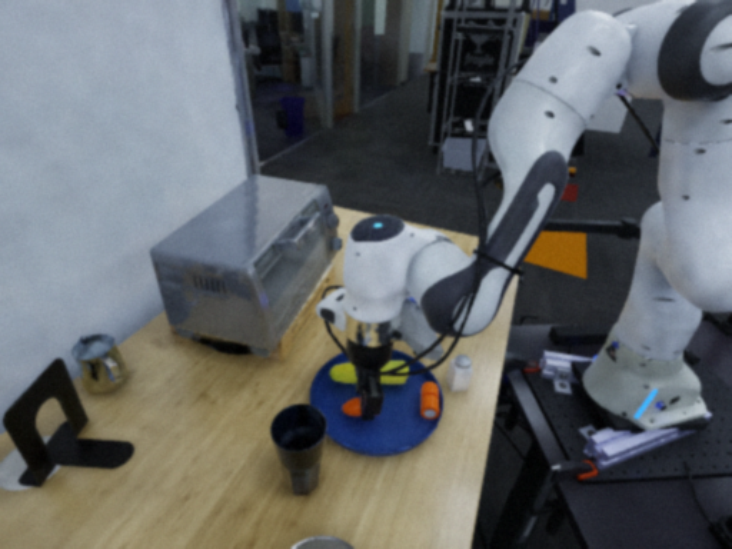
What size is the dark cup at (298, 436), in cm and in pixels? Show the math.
True size ≈ 13.9 cm
Opposite edges: (298, 404), (298, 496)
Size in the image = 496 − 404 = 92 px
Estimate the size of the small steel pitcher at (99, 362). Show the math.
True size ≈ 11.1 cm
Opposite edges: (90, 334), (110, 391)
Size in the image = √((110 − 90)² + (391 − 334)²) = 60 px
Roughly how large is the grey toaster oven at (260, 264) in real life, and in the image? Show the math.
True size ≈ 42.8 cm
Opposite edges: (174, 327), (334, 212)
Size in the image = √((334 − 174)² + (327 − 212)²) = 197 px
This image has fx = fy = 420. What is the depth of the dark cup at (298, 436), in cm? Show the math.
Distance from the camera = focal length × true size ÷ size in the image = 420 × 13.9 ÷ 92 = 63.5 cm
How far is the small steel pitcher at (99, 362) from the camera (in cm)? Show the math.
Distance from the camera = focal length × true size ÷ size in the image = 420 × 11.1 ÷ 60 = 77.7 cm
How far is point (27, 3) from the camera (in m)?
0.655
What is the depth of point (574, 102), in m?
0.491
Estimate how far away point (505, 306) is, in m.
1.051
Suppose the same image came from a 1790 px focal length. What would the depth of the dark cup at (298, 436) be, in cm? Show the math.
Distance from the camera = focal length × true size ÷ size in the image = 1790 × 13.9 ÷ 92 = 270.4 cm
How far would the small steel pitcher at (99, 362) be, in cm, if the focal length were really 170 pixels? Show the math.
Distance from the camera = focal length × true size ÷ size in the image = 170 × 11.1 ÷ 60 = 31.4 cm
